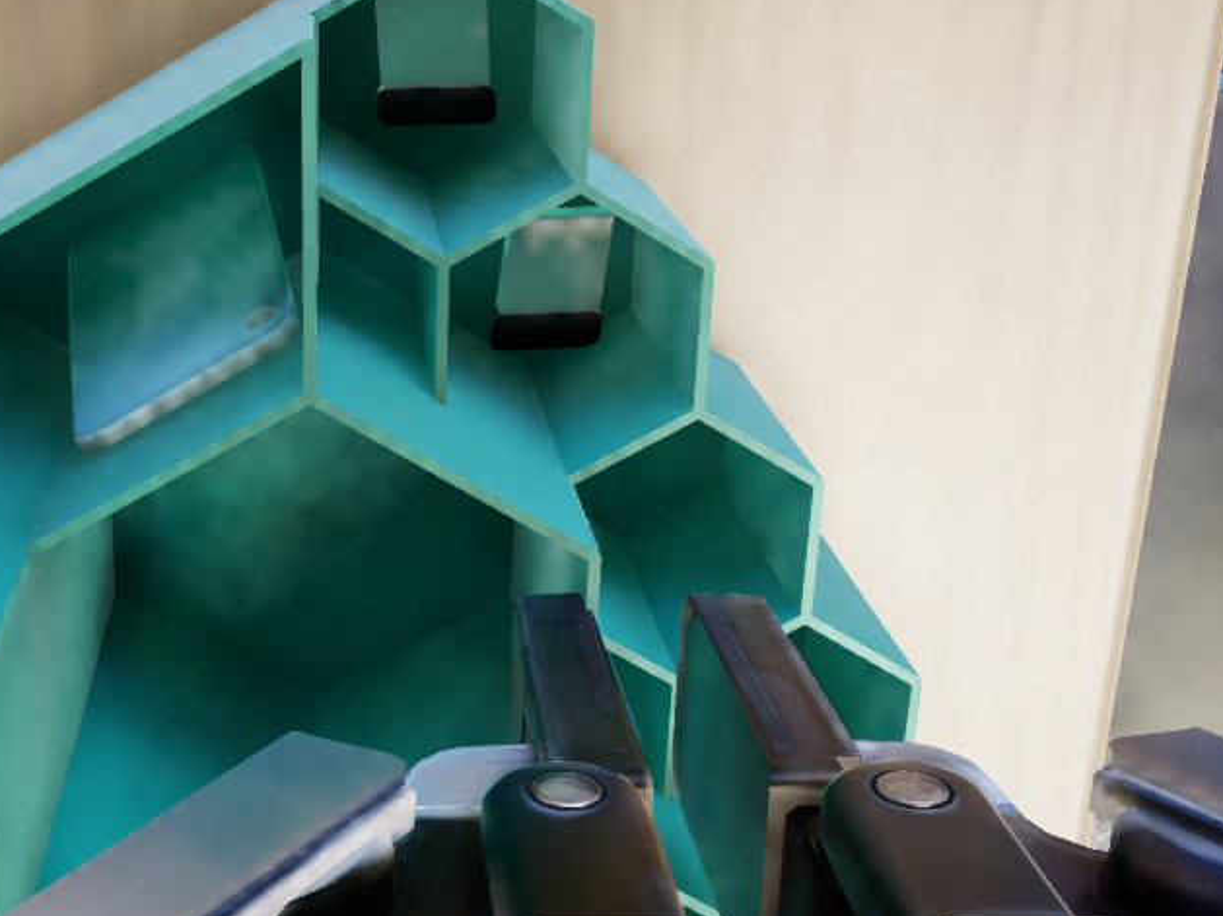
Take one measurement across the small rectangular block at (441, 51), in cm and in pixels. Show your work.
Real span ~ 1.2 cm
Opposite edges: (379, 54), (487, 50)
Apparent span = sqrt((487 - 379)**2 + (54 - 50)**2) = 108 px
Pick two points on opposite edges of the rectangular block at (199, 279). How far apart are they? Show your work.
Real span ~ 2.5 cm
Opposite edges: (70, 354), (277, 235)
Apparent span = sqrt((277 - 70)**2 + (354 - 235)**2) = 239 px
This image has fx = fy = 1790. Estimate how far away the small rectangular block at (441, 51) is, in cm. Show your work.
Distance from the camera = focal length * real span / apparent span = 1790 * 1.2 / 108 = 19.9 cm
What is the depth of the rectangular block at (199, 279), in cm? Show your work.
Distance from the camera = focal length * real span / apparent span = 1790 * 2.5 / 239 = 18.7 cm
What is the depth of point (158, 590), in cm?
22.5
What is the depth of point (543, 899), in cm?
11.2
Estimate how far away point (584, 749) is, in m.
0.137
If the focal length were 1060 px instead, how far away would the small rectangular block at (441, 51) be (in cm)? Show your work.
Distance from the camera = focal length * real span / apparent span = 1060 * 1.2 / 108 = 11.8 cm
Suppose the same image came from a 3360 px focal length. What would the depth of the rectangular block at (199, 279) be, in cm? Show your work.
Distance from the camera = focal length * real span / apparent span = 3360 * 2.5 / 239 = 35.1 cm
